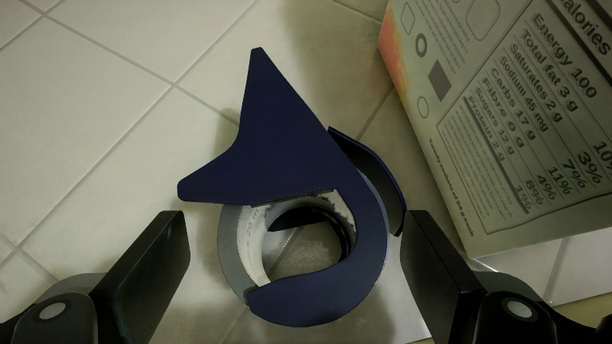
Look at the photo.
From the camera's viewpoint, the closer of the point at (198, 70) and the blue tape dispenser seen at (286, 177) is the blue tape dispenser seen at (286, 177).
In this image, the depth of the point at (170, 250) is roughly 0.091 metres.
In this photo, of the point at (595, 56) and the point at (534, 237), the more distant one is the point at (534, 237).
